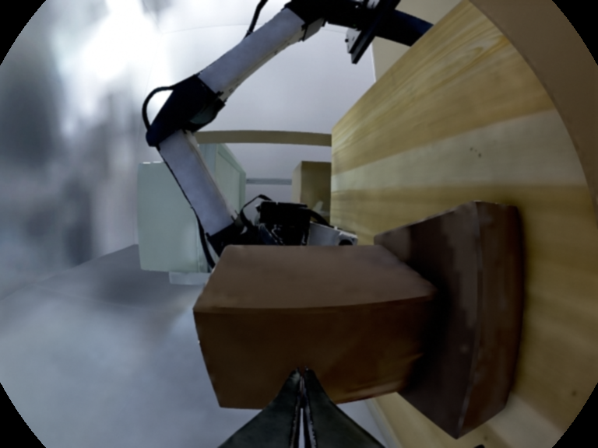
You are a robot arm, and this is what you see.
Operator: I'd like the distance from the camera to the brown carton near 474,306. Don't use digits.
Robot: One hundred four millimetres.
Operator: What's the distance to the spot at 448,216 from the camera position? Don't use digits.
Robot: One hundred thirty-five millimetres.
Operator: What's the depth to the spot at 466,337? Don't use digits.
Robot: One hundred six millimetres.
Operator: Need the closer of the spot at 298,424 and the spot at 237,249 to the camera.
Robot: The spot at 298,424.
Operator: Please report the distance between the lens and the spot at 202,332. Don't use digits.
Robot: One hundred fifteen millimetres.
Operator: does the spot at 326,167 exceed 1300 millimetres in distance from the camera
Reply YES or NO.
Robot: NO.
